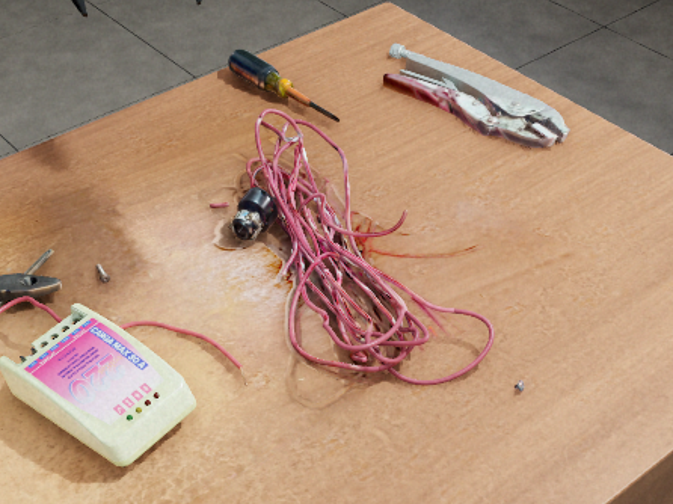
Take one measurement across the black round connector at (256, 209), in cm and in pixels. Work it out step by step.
True size ≈ 4.3 cm
Opposite edges: (233, 233), (271, 196)
Size in pixels = √((271 - 233)² + (233 - 196)²) = 53 px
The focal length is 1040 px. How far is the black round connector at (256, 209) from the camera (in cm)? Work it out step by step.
Depth = focal length · true size / size in pixels = 1040 · 4.3 / 53 = 84.4 cm
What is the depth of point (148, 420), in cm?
67.9
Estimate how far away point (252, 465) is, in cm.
68.8
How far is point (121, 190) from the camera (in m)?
0.897
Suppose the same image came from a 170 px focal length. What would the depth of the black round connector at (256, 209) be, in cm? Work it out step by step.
Depth = focal length · true size / size in pixels = 170 · 4.3 / 53 = 13.8 cm
